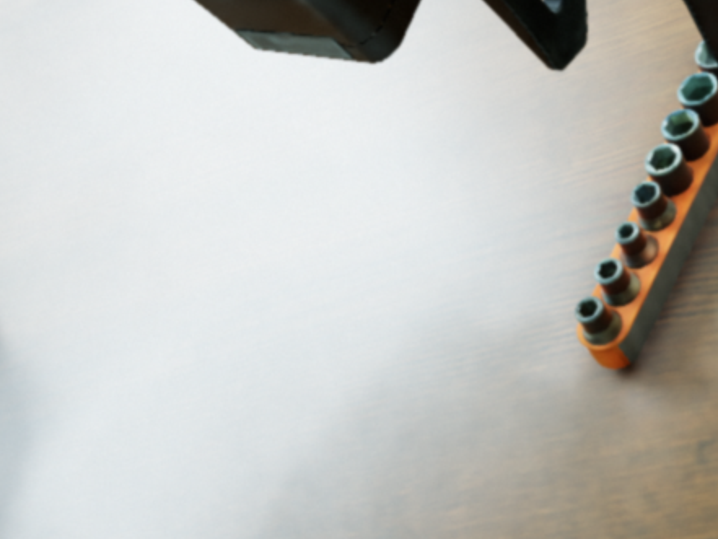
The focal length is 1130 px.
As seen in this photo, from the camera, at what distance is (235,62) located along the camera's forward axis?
1.637 ft

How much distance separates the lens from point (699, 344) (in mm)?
304

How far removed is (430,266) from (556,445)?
0.283ft

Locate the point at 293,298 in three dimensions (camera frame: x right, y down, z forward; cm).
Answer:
(-2.2, 1.0, 40.1)

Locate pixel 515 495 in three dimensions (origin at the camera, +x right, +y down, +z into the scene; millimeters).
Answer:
(43, 63, 310)

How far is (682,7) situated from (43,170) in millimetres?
296

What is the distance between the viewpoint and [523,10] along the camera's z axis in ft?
0.940

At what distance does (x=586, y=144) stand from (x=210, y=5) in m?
0.180

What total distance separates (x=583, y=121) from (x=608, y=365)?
9.7 cm

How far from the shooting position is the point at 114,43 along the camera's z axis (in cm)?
56.0

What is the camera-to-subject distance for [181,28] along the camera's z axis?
537mm

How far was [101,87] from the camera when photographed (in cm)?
54.5

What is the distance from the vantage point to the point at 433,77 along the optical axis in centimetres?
42.5

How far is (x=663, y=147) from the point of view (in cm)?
31.8

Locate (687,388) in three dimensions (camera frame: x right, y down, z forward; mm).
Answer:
(89, 32, 299)

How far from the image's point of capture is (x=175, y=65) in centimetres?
52.2
